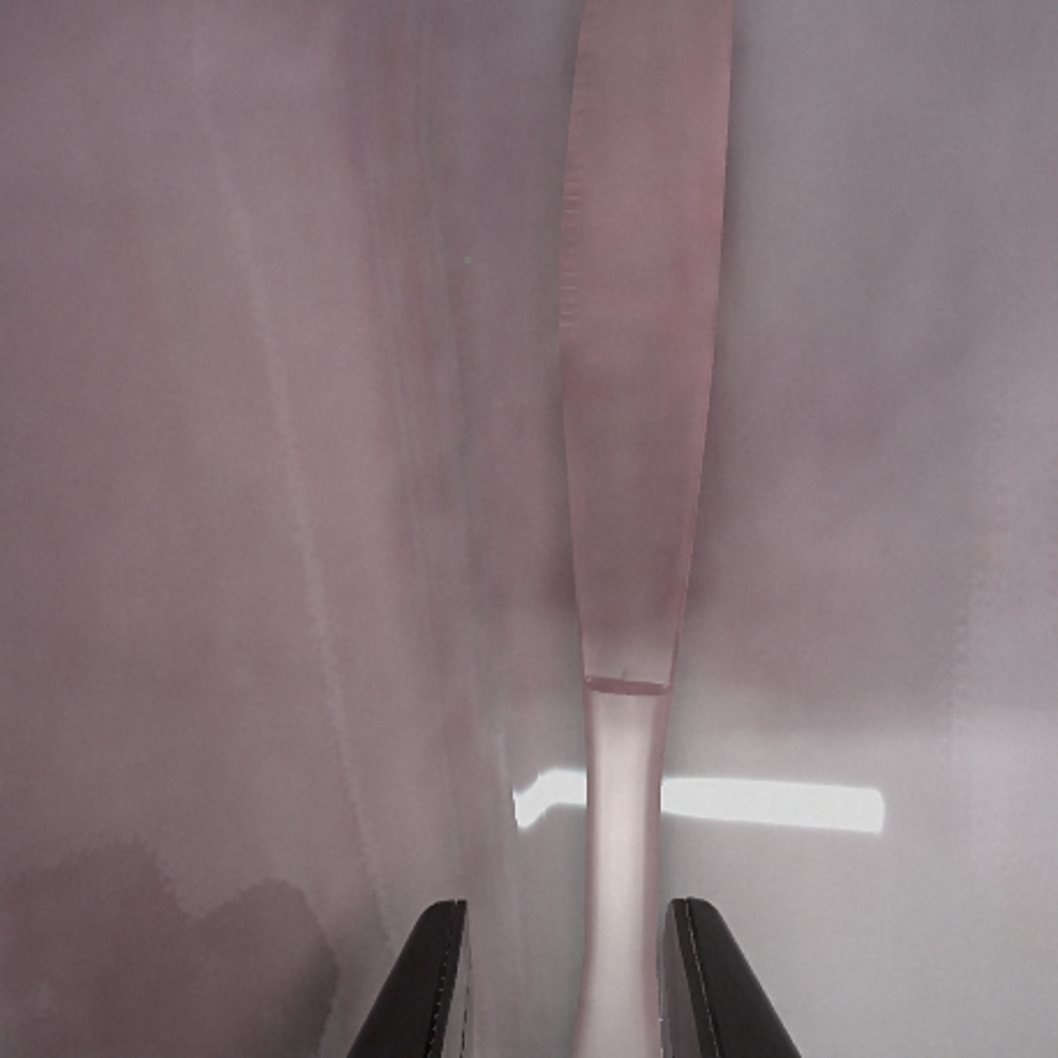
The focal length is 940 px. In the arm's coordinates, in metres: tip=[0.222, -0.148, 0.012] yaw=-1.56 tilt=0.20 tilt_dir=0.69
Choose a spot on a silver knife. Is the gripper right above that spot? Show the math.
Silver knife: pixel (645, 435)
Going straight down, the gripper lands at: (592, 813)
Gap right in the image ≈ 0.005 m
Gap up in the image ≈ 0.048 m
Image right, in the arm's axes = (cos(yaw), sin(yaw)) = (cos(-1.56), sin(-1.56)) = (0.011, -1.000)
Image up, in the arm's axes = (-sin(yaw), cos(yaw)) = (1.000, 0.011)
Move = gap right · image right + gap up · image up = 0.005 · (0.011, -1.000) + 0.048 · (1.000, 0.011) = (0.048, -0.004) m
Goal = tip + move = (0.222, -0.148) + (0.048, -0.004) = (0.270, -0.152) m
Distance to move = √(0.048² + (-0.004)²) = 0.048 m
Lined up (within 0.02 m)? 0.048 ≥ 0.02, so no
